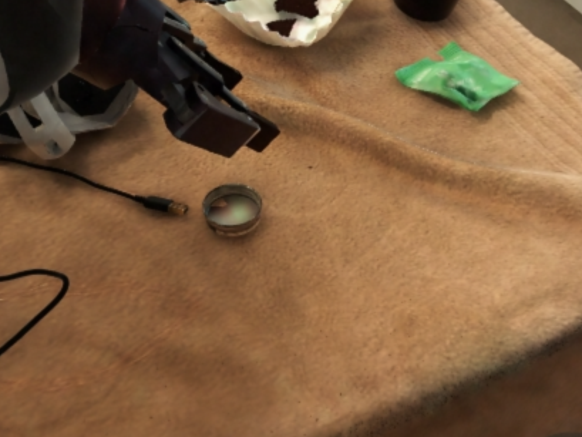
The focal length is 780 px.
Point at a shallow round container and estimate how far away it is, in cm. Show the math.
Position in the image: (241, 198)
Opposite edges: (202, 209), (261, 209)
Span in pixels = 261 - 202 = 59 px
Real span ≈ 4.5 cm
Distance from the camera = focal length · real span / span in pixels = 780 · 4.5 / 59 = 59.5 cm
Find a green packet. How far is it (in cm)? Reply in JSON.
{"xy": [466, 71], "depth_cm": 71.4}
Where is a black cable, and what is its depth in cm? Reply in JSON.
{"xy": [164, 207], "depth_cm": 58.6}
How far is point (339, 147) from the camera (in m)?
0.652
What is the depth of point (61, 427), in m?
0.476
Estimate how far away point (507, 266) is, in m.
0.597
